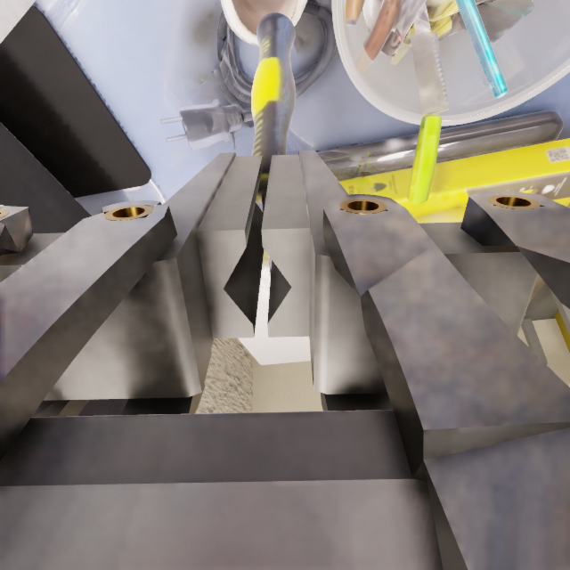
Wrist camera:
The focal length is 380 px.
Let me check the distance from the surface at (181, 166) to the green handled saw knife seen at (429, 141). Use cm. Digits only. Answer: 26.1
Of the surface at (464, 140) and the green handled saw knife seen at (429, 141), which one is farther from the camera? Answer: surface at (464, 140)
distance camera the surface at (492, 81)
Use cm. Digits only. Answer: 23.0
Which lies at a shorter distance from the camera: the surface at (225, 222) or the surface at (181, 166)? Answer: surface at (225, 222)
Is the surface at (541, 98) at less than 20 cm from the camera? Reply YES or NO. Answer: NO
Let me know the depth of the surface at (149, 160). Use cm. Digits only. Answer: 39.6
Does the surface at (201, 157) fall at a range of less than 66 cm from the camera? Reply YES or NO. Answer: YES
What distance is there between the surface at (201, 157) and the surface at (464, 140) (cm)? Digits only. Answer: 25.5
